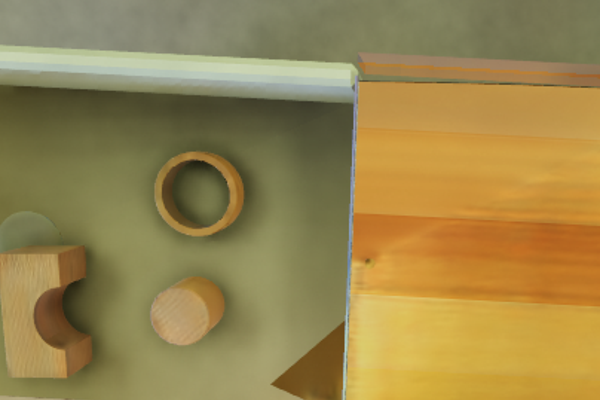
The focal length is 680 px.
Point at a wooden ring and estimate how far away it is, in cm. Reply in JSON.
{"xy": [162, 197], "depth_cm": 32.6}
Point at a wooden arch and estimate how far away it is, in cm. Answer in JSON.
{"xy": [49, 330], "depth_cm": 33.5}
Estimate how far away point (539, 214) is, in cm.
24.9
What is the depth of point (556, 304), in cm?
25.6
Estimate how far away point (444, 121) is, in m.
0.243
